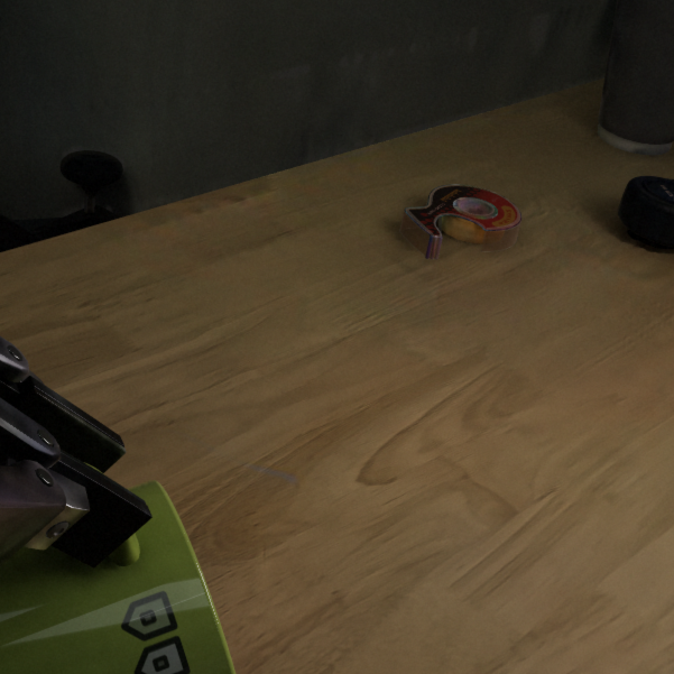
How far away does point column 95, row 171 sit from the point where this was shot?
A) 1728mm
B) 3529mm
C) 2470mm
A)
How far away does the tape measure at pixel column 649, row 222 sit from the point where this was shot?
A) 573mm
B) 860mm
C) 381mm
B)
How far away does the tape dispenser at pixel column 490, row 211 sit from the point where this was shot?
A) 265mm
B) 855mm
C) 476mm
B)
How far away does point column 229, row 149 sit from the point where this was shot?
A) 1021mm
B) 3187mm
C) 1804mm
C)
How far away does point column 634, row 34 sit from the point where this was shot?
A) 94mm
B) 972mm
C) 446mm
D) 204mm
B)
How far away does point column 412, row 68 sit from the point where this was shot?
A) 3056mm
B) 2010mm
B)
